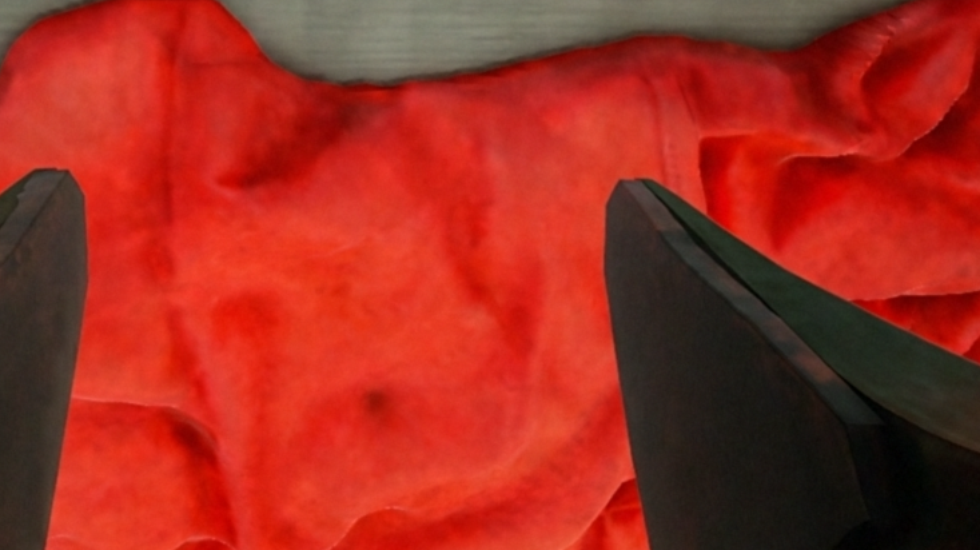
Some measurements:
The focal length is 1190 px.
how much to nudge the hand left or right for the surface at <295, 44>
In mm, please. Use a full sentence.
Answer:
With respect to the gripper tips, the lateral displacement of the surface at <295, 44> is 10 mm to the left.
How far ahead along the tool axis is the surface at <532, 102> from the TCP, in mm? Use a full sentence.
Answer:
The gripper's remaining advance to be level with the surface at <532, 102> is 76 mm.
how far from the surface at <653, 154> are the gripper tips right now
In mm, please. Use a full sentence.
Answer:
The distance separating the surface at <653, 154> from the fingertips is 138 mm.
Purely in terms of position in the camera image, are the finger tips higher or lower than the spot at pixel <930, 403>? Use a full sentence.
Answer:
In the camera image, the finger tips appear higher than the spot at pixel <930, 403>.
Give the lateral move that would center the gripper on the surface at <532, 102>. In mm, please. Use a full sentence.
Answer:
To be in line with the surface at <532, 102>, the fingertips should slide 42 mm to the right.
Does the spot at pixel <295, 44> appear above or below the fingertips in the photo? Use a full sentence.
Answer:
In the photo, the spot at pixel <295, 44> is above the fingertips.
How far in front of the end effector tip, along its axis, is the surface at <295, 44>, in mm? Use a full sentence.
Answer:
Only counting the approach direction, the surface at <295, 44> is forward of the fingertip plane by 80 mm.
